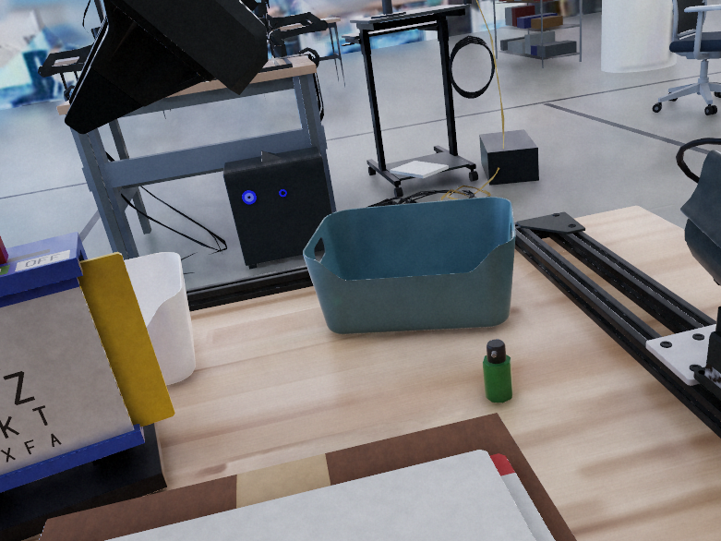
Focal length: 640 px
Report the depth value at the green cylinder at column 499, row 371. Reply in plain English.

The range from the camera to the green cylinder at column 499, row 371 is 464 mm.

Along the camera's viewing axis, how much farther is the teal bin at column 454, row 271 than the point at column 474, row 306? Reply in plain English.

Relative to the point at column 474, row 306, the teal bin at column 454, row 271 is further back by 120 mm.

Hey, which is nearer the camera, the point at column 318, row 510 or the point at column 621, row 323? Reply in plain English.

Looking at the point at column 318, row 510 and the point at column 621, row 323, what sits nearer the lens is the point at column 318, row 510.

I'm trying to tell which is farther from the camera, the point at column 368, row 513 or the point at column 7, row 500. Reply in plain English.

Of the two, the point at column 368, row 513 and the point at column 7, row 500, the farther is the point at column 7, row 500.

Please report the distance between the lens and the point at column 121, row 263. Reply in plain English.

The estimated depth of the point at column 121, row 263 from the camera is 410 mm.

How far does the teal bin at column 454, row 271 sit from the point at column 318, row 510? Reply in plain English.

The teal bin at column 454, row 271 lies at a distance from the point at column 318, row 510 of about 489 mm.

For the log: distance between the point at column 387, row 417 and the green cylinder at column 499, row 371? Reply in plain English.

The segment joining the point at column 387, row 417 and the green cylinder at column 499, row 371 has a length of 92 mm.

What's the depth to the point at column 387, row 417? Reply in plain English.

Along the camera's viewing axis, the point at column 387, row 417 is 483 mm out.

